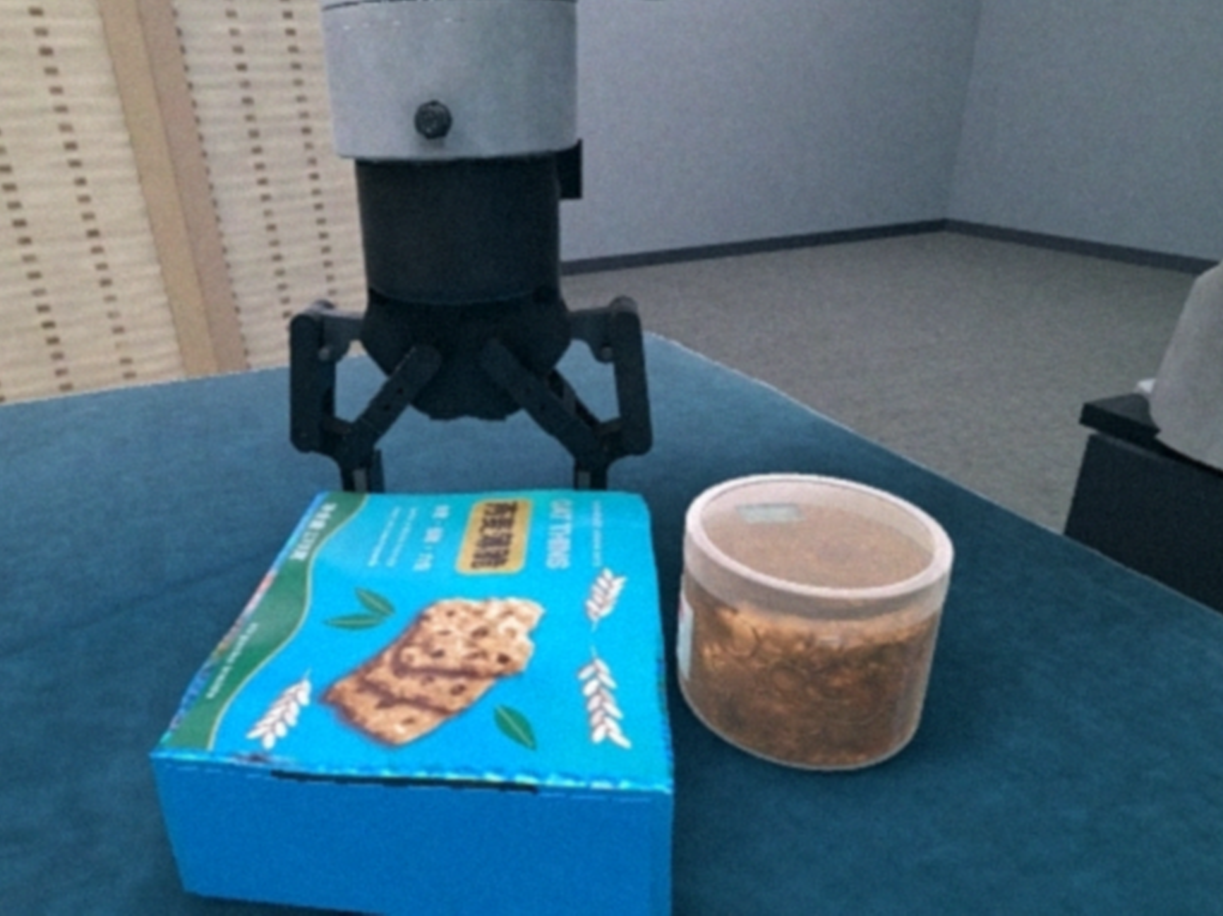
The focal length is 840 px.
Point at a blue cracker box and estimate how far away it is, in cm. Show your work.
Location: (485, 667)
Opposite edges: (182, 702), (666, 702)
Size in the image = 666 - 182 = 484 px
True size ≈ 13.5 cm
Depth = focal length × true size / size in the image = 840 × 13.5 / 484 = 23.4 cm
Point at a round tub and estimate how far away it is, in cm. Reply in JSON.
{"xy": [864, 722], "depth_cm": 25.8}
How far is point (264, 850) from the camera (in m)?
0.22
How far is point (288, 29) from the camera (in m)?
0.89
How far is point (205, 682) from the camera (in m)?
0.24
